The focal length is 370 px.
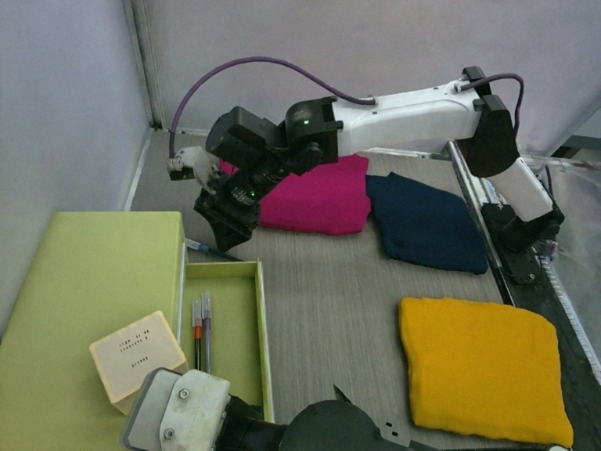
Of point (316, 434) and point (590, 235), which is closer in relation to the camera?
point (316, 434)

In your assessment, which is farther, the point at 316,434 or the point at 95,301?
the point at 95,301

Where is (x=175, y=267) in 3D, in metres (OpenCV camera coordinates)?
(-0.148, 0.050, 0.442)

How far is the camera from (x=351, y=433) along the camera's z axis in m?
0.191

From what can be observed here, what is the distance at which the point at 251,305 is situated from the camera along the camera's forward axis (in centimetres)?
58.2

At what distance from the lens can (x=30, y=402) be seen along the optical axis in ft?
1.114

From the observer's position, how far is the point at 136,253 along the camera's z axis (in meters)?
0.443

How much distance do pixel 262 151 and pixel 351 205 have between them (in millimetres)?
302

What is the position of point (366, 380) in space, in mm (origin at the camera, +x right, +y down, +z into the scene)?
(103, 242, 581)

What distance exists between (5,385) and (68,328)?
67mm

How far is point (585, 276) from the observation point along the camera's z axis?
0.779 m

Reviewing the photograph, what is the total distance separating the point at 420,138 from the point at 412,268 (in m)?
0.307

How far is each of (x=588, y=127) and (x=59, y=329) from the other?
1400 millimetres

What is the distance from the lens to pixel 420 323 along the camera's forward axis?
0.622 m

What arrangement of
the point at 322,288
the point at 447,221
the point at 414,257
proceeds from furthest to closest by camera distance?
the point at 447,221 → the point at 414,257 → the point at 322,288

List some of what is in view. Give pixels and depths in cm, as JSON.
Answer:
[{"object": "dark brown pen", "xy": [197, 331], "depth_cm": 53.4}, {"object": "pale purple pen", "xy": [210, 372], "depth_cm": 50.7}, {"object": "folded dark blue cloth", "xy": [404, 218], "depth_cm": 75.3}]

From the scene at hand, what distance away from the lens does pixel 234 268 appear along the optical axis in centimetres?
58.0

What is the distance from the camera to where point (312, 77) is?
1.598 feet
